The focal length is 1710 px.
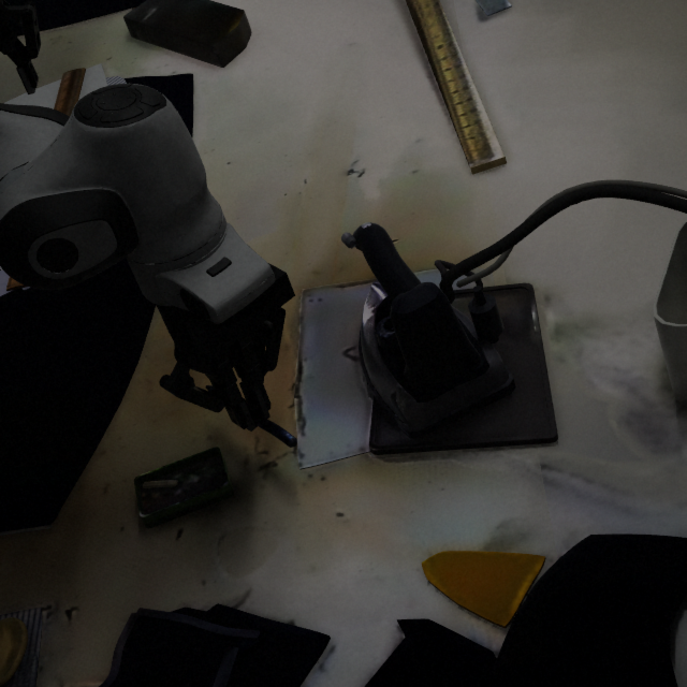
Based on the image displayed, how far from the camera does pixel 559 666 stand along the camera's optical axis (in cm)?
126.6

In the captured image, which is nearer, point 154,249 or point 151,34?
point 154,249

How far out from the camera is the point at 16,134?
4.576 feet

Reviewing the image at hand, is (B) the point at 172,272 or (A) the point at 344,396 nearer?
(B) the point at 172,272

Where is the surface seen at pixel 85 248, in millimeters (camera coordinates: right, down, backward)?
(-201, -74, -1333)

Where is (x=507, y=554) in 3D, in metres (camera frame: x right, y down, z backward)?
(0.133, 0.171, -1.392)

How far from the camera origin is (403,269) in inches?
58.69

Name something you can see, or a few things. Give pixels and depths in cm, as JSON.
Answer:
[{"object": "dark grey block", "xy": [209, 44], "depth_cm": 210.6}, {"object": "long wooden ruler", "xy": [434, 26], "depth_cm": 203.5}]

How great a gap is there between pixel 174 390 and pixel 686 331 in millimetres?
431

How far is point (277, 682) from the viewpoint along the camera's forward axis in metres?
1.356

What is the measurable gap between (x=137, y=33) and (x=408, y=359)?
91.6cm

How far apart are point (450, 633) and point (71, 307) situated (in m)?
0.664

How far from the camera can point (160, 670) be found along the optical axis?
4.556 ft

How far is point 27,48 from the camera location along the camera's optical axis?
192.3cm

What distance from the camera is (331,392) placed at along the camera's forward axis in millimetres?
1606

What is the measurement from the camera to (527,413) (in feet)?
4.936

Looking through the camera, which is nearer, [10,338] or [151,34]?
[10,338]

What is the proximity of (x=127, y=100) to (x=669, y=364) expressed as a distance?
501 mm
